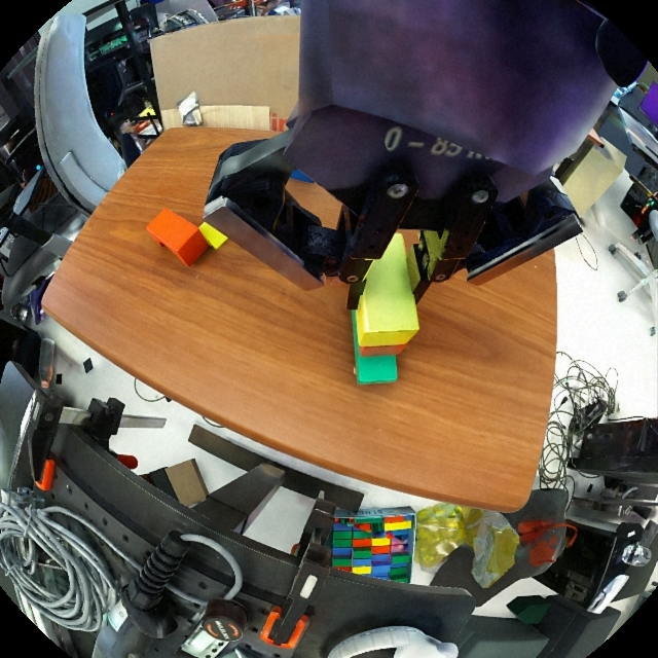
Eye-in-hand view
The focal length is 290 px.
### I'd like to know the distance between the grey chair at column 81, row 151 and the corded black cylinder at column 156, row 569.
33.0 in

### I want to know how far the point at column 166, row 125 is from the camera.
14.0 in

### Along the viewing direction, how far away is the point at column 301, row 257?
4.1 in

### What's the range from the camera to the corded black cylinder at column 156, row 569?
4.9 in

